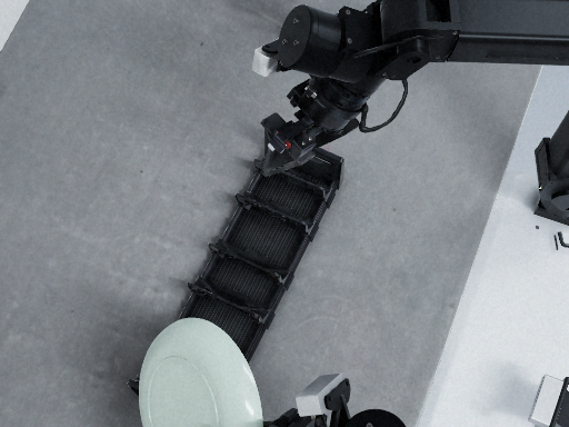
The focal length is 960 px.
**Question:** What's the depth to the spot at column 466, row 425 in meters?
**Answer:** Approx. 1.25 m

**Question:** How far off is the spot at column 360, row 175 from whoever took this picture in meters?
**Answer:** Approx. 1.38 m

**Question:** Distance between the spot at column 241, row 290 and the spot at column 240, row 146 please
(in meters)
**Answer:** Approx. 0.22 m

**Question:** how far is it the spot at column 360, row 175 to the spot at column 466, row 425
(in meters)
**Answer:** Approx. 0.38 m

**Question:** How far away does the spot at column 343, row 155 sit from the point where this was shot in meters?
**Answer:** Approx. 1.39 m

